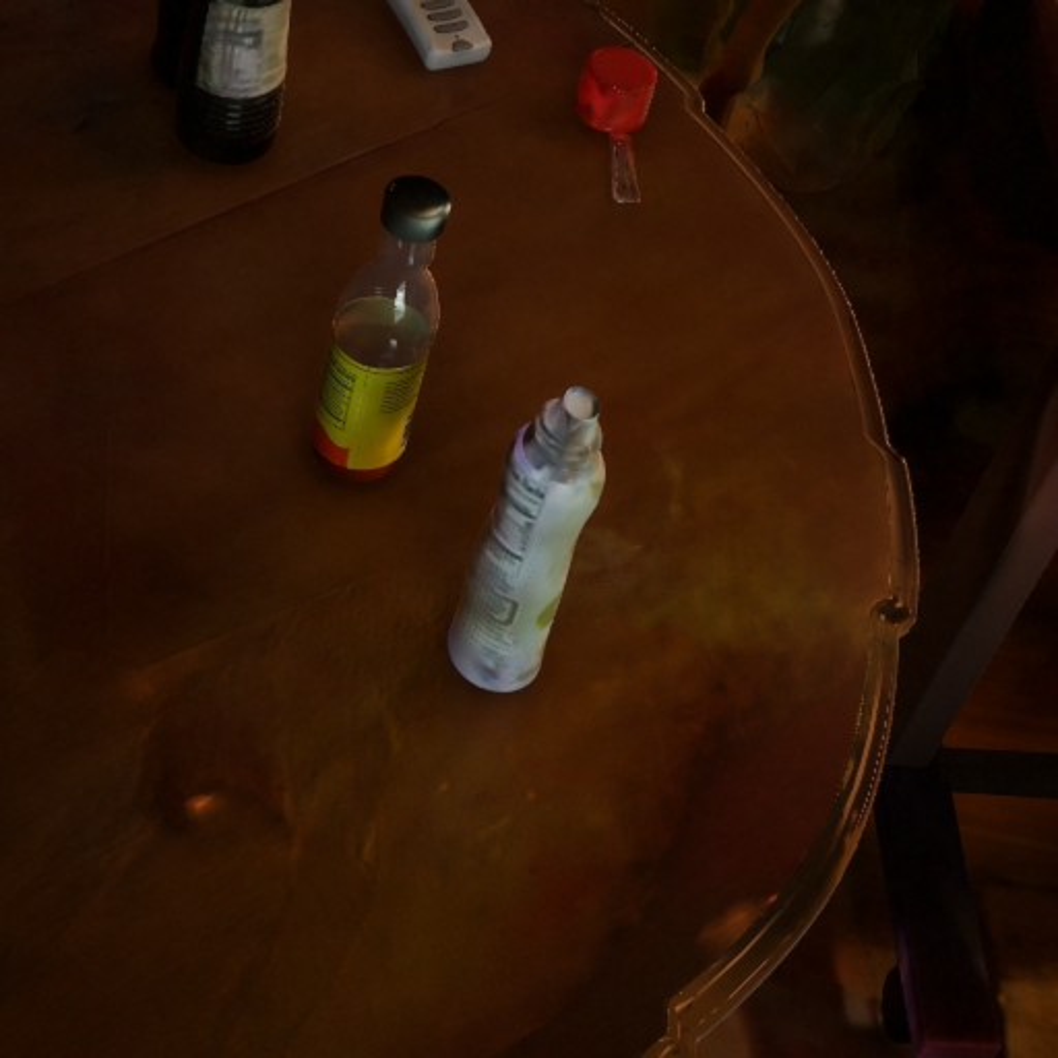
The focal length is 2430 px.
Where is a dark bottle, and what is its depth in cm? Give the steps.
Pixel: (249, 75)
Endpoints: (177, 73), (283, 86)
Span in the image = √((283 − 177)² + (86 − 73)²) = 107 px
Physical span ≈ 6.5 cm
Depth = focal length × physical span / span in the image = 2430 × 6.5 / 107 = 147.6 cm
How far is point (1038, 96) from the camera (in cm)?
188.8
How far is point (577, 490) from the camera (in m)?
1.21
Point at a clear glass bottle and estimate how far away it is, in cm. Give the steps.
Pixel: (375, 362)
Endpoints: (326, 345), (425, 368)
Span in the image = √((425 − 326)² + (368 − 345)²) = 102 px
Physical span ≈ 5.6 cm
Depth = focal length × physical span / span in the image = 2430 × 5.6 / 102 = 133.4 cm
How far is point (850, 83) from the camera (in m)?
2.58
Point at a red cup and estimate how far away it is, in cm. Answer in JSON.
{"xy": [600, 91], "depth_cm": 163.0}
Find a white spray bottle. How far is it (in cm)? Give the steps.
Pixel: (503, 647)
Endpoints: (485, 521), (571, 551)
Span in the image = √((571 − 485)² + (551 − 521)²) = 91 px
Physical span ≈ 4.9 cm
Depth = focal length × physical span / span in the image = 2430 × 4.9 / 91 = 130.8 cm
